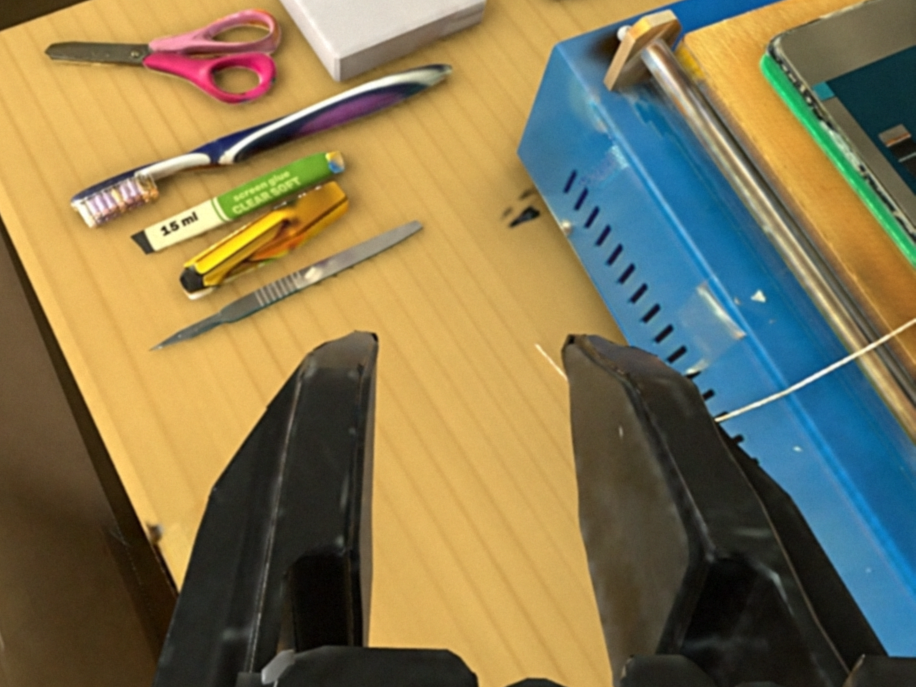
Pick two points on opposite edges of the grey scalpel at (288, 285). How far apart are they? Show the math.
Physical span ≈ 13.4 cm
Edges: (157, 348), (419, 223)
Apparent span = √((419 - 157)² + (348 - 223)²) = 290 px
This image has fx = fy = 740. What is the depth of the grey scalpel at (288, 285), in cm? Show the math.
Depth = focal length · physical span / apparent span = 740 · 13.4 / 290 = 34.2 cm
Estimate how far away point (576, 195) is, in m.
0.33
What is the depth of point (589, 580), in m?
0.30
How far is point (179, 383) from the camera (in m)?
0.32
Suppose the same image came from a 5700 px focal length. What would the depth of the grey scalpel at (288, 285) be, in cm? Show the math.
Depth = focal length · physical span / apparent span = 5700 · 13.4 / 290 = 263.4 cm
